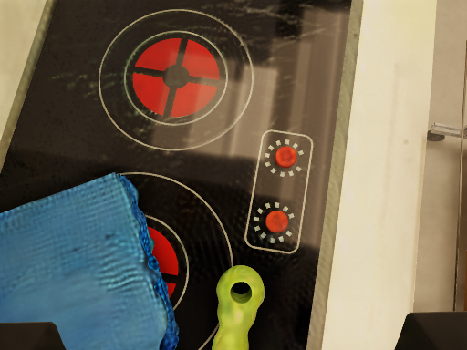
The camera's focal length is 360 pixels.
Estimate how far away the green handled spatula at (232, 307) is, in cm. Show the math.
True span ≈ 1.8 cm
Opposite edges: (218, 306), (257, 309)
Span in the image = √((257 − 218)² + (309 − 306)²) = 39 px
Depth = focal length × true span / span in the image = 360 × 1.8 / 39 = 16.6 cm
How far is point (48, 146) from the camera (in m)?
0.207
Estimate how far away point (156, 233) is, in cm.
19.7
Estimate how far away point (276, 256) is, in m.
0.195
